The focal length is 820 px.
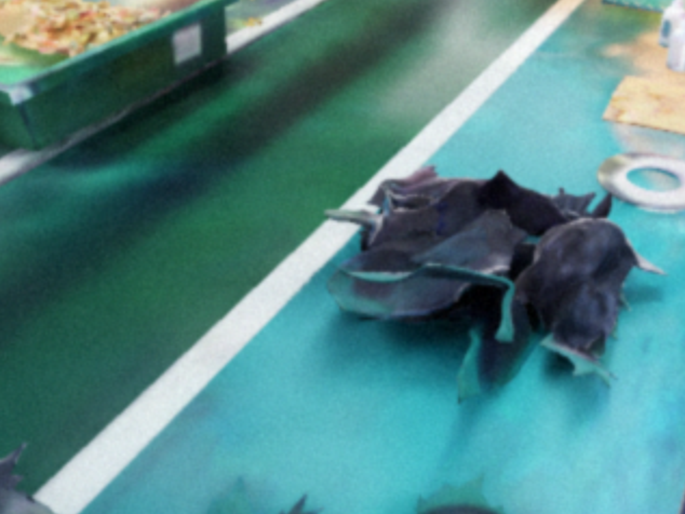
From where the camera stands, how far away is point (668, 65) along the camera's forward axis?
127.4 centimetres

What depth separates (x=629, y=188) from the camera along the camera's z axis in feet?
3.132

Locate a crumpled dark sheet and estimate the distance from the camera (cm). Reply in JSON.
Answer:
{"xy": [593, 366], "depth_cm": 66.3}

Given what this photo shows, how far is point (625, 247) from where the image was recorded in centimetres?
75.5

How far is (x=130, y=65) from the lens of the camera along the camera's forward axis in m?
1.180

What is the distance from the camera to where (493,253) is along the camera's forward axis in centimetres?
77.7

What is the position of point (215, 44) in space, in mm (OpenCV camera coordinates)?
(-188, -321, 1319)

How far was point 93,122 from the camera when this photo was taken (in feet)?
3.780

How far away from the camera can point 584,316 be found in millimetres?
705

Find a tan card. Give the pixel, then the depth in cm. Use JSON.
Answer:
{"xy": [683, 106], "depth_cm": 115.4}

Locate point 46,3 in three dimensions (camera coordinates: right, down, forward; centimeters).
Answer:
(-44.7, -38.5, 136.4)

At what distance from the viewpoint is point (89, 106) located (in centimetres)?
113.8

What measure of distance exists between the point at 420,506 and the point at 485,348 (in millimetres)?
166
